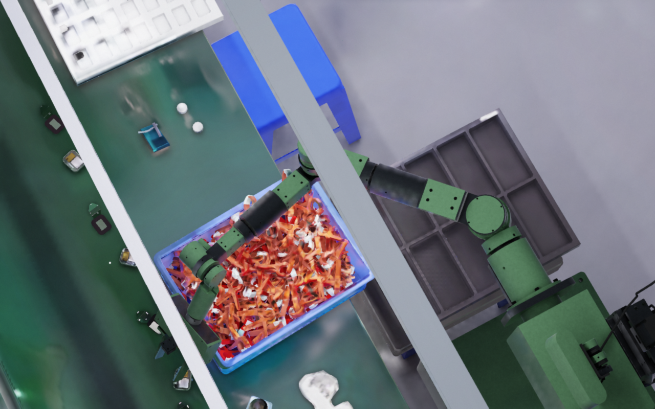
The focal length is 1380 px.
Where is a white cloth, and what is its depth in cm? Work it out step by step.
Position in the image: (323, 387)
Endpoints: (310, 402), (338, 386)
Apparent size = √((338 - 310)² + (402 - 386)²) = 32 px
True size ≈ 7.6 cm
Depth = focal length · true size / apparent size = 1380 · 7.6 / 32 = 327.8 cm
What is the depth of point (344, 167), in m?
2.089
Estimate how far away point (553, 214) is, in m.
3.481
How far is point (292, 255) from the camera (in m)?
3.156
